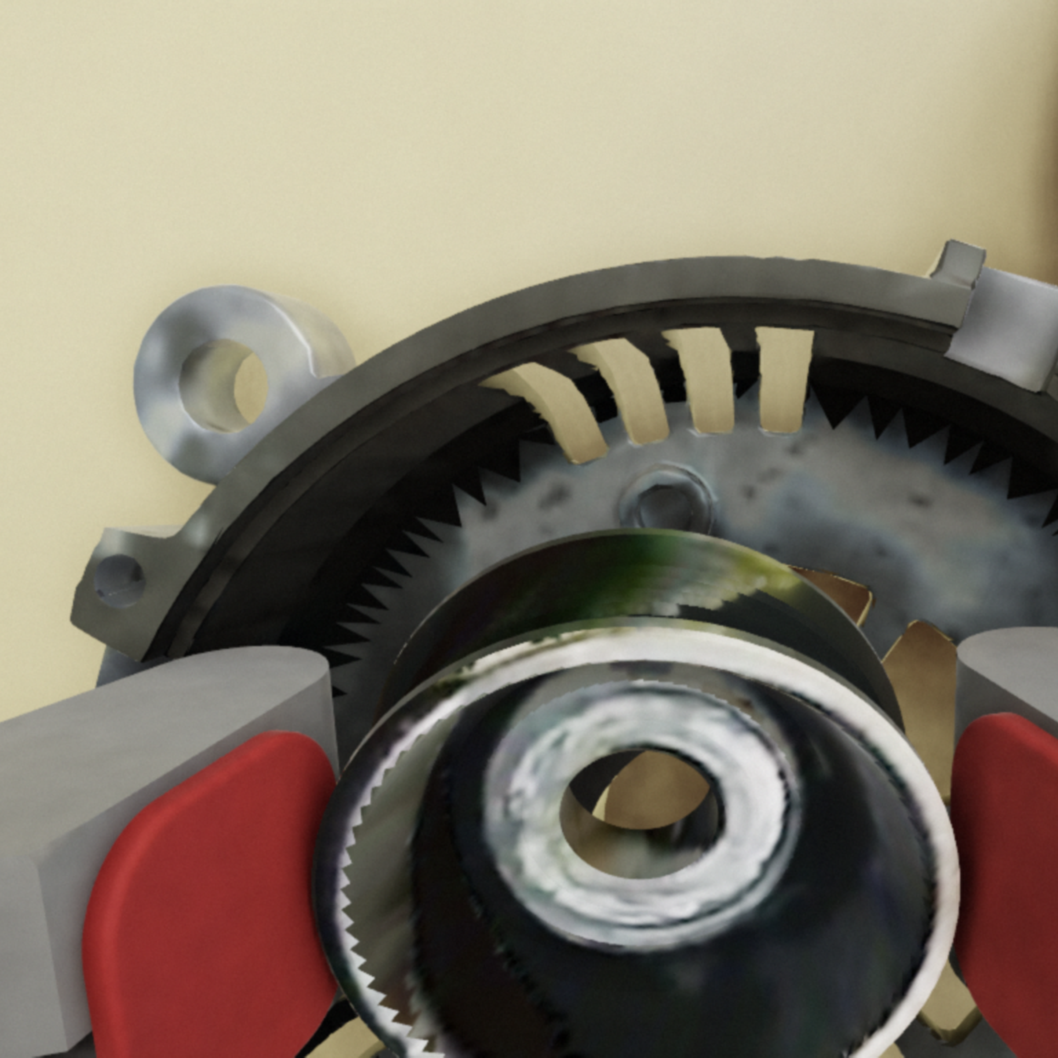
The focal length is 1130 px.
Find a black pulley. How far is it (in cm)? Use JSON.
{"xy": [471, 922], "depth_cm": 12.3}
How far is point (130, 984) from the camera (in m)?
0.084
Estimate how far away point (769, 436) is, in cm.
14.3
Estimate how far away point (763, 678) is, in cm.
9.7
